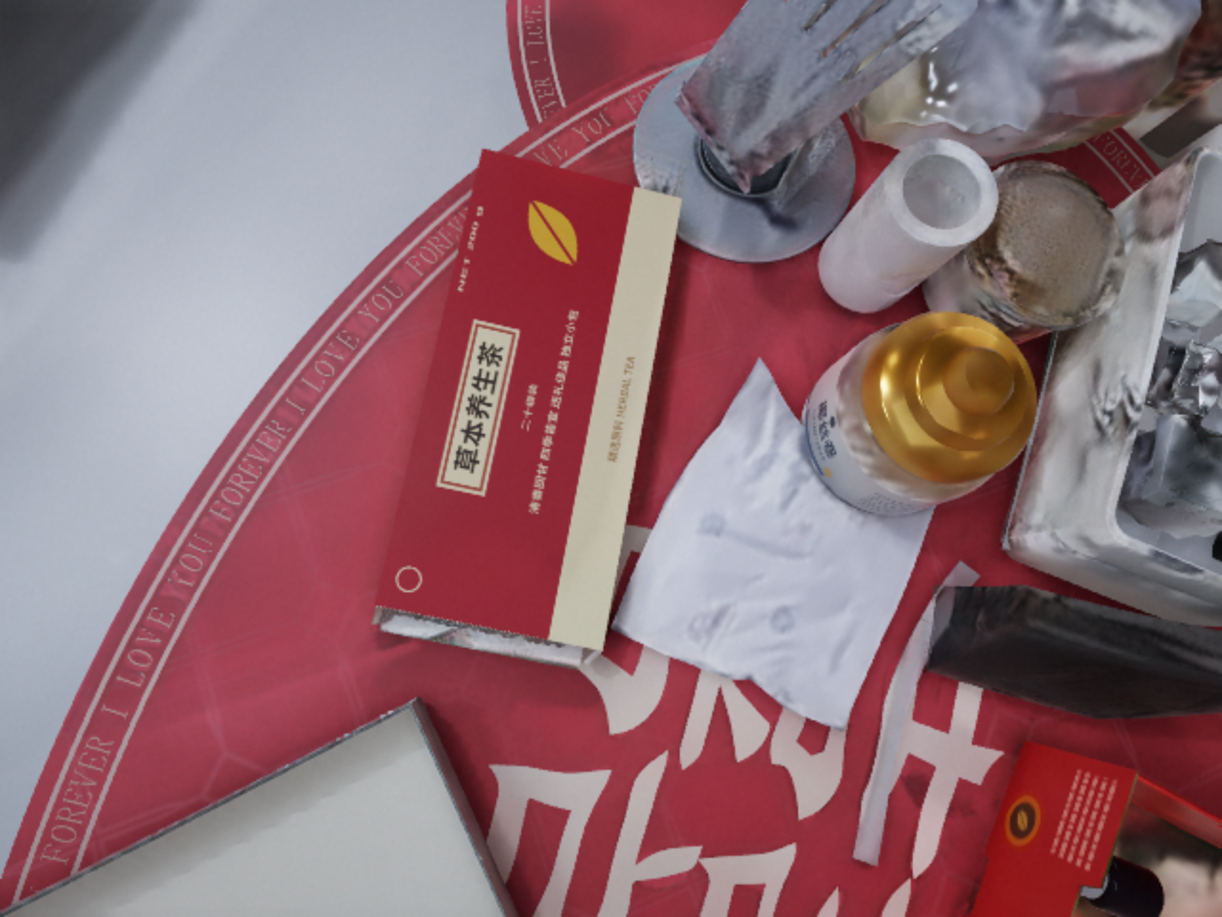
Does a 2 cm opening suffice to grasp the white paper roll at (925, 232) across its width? nope
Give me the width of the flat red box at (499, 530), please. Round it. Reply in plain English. Approximately 13 cm.
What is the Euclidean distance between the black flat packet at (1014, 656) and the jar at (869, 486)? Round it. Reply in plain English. Around 12 cm, point to point.
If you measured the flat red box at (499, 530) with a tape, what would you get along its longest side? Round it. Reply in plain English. Best guess, 29 cm.
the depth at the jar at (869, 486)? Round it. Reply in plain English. Roughly 44 cm from the viewpoint.
